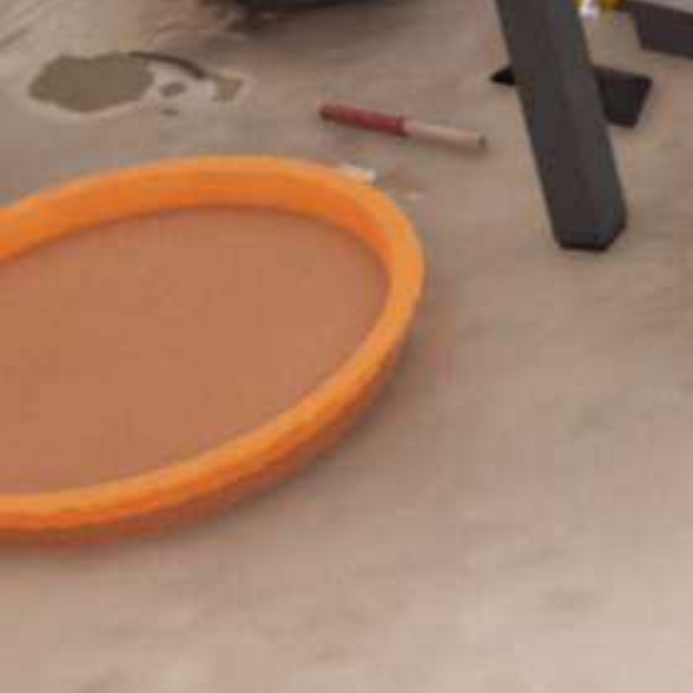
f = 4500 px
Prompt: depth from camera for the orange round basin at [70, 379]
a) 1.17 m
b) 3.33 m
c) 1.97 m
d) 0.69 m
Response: b)

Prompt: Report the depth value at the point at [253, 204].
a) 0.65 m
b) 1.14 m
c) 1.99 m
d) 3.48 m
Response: d)

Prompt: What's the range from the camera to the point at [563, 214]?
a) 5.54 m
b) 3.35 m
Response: b)

